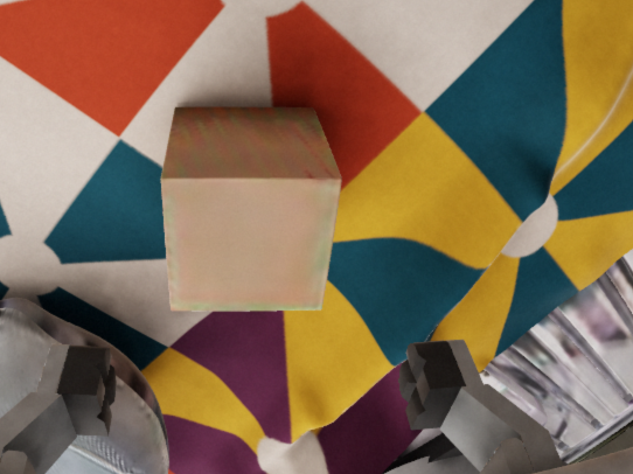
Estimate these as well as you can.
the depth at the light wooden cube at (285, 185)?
About 6.7 inches.

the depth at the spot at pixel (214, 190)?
About 6.6 inches.

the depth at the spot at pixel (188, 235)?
About 6.9 inches.

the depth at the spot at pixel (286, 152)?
About 7.2 inches.

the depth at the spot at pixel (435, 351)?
About 5.1 inches.

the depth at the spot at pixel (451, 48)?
About 8.4 inches.

